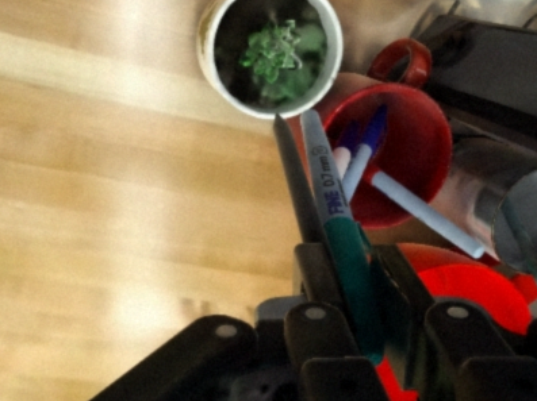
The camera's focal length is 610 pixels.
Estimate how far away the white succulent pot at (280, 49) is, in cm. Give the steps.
Real span ≈ 8.8 cm
Edges: (196, 47), (343, 47)
Span in pixels = 343 - 196 = 147 px
Distance from the camera = focal length × real span / span in pixels = 610 × 8.8 / 147 = 36.5 cm
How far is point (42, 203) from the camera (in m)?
0.407
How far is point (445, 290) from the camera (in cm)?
49.3
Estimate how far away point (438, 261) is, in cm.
39.8
